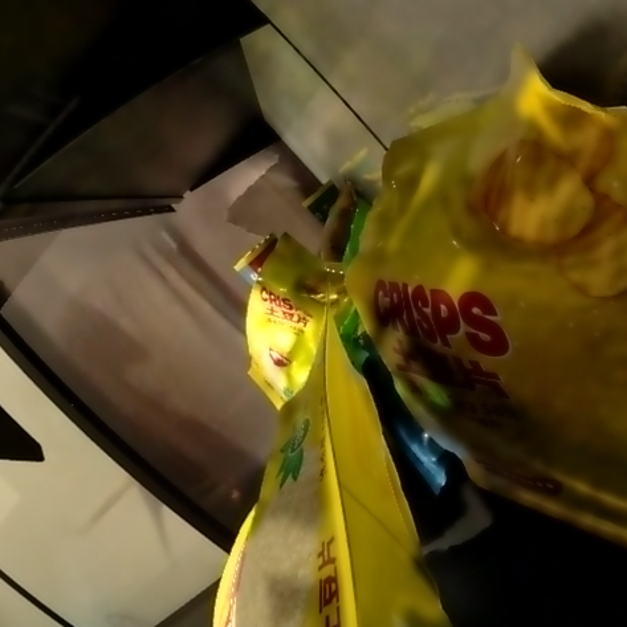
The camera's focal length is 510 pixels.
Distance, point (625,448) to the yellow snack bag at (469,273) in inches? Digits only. 2.8
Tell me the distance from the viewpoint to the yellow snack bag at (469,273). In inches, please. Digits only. 5.5
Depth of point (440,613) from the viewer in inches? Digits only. 5.3
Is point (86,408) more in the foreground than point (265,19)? nope
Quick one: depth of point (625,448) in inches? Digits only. 5.0
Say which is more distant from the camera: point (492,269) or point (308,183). point (308,183)
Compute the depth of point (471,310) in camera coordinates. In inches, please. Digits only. 5.6
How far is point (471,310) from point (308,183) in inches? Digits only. 47.3
